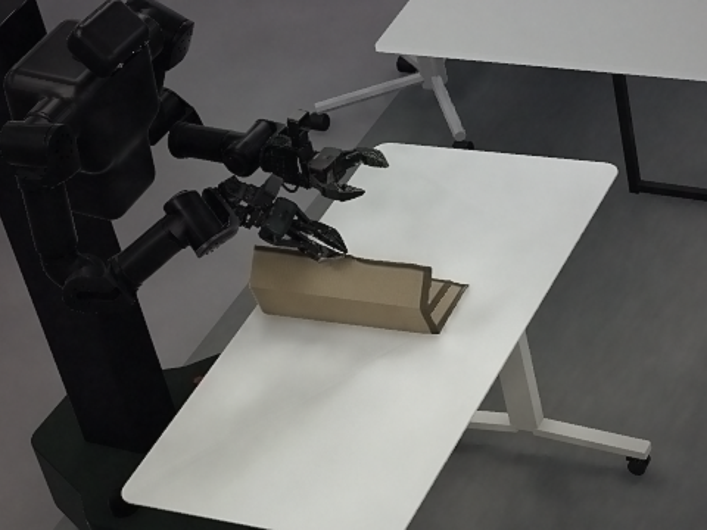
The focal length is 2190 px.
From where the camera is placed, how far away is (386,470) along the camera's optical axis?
4.072 m

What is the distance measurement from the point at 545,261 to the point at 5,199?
45.31 inches

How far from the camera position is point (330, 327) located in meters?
4.456

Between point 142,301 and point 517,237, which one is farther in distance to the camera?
point 142,301

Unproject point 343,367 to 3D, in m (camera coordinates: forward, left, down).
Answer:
(4.344, 0.019, 0.203)

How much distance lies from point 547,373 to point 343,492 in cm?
148.6

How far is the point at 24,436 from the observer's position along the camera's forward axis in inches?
222.50

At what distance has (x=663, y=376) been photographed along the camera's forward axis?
534.5 cm

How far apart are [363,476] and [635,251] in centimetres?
189.0

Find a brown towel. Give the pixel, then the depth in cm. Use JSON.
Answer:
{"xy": [338, 289], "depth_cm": 438.3}

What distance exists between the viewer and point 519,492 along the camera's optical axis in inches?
201.49

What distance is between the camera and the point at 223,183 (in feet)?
14.134

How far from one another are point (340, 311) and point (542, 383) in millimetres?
1128

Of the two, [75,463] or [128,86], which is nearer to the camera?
[128,86]

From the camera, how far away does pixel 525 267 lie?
14.695ft

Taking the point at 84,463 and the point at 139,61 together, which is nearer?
the point at 139,61

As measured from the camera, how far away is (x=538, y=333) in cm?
557.2

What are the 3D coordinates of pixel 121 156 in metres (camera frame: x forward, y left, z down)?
(4.420, 0.467, -0.218)
